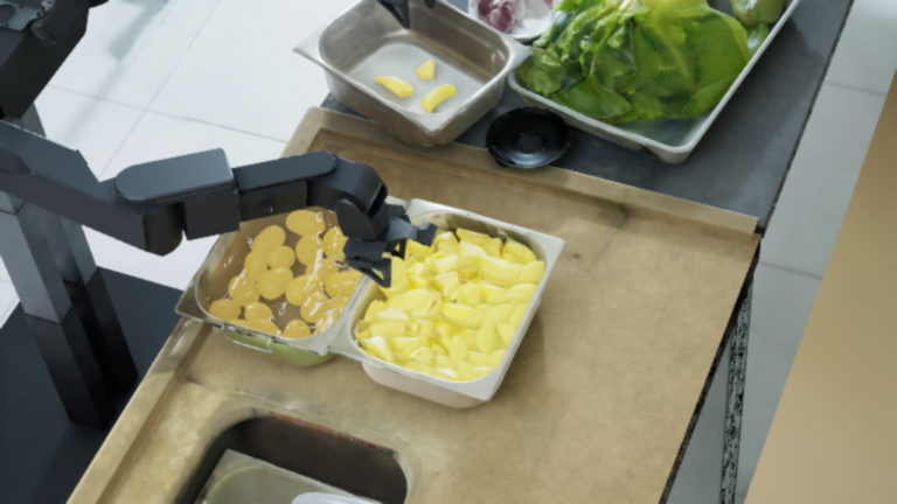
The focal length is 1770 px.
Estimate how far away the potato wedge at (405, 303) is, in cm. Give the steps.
Physical span ≈ 6.0 cm
Opposite edges: (392, 308), (428, 295)
Apparent span = sqrt((428 - 392)^2 + (308 - 295)^2) = 38 px
Distance from the camera = focal length * physical span / apparent span = 1770 * 6.0 / 38 = 279.5 cm
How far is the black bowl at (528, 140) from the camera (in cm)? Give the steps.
Physical span ≈ 14.5 cm
Opposite edges: (485, 137), (571, 137)
Apparent span = 571 - 485 = 86 px
Distance from the camera = focal length * physical span / apparent span = 1770 * 14.5 / 86 = 298.4 cm
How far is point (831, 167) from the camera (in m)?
4.161
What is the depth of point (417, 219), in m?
2.829
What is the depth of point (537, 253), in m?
2.790
